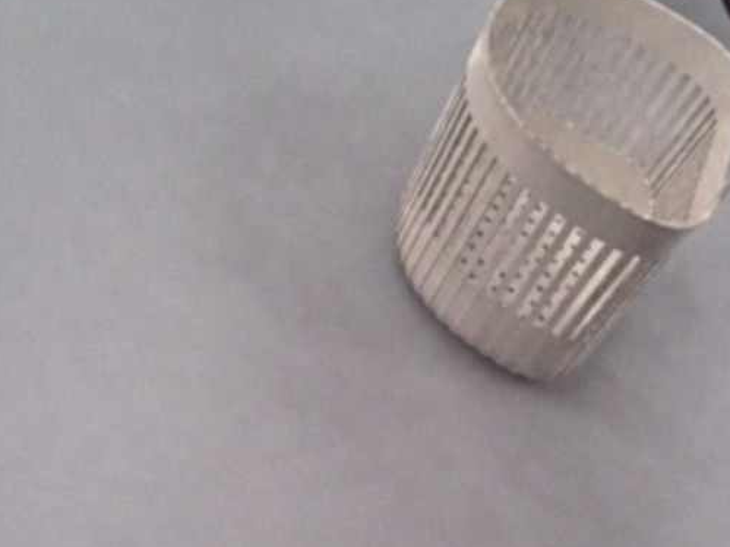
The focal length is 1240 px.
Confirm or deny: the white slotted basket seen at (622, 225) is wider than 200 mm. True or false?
false
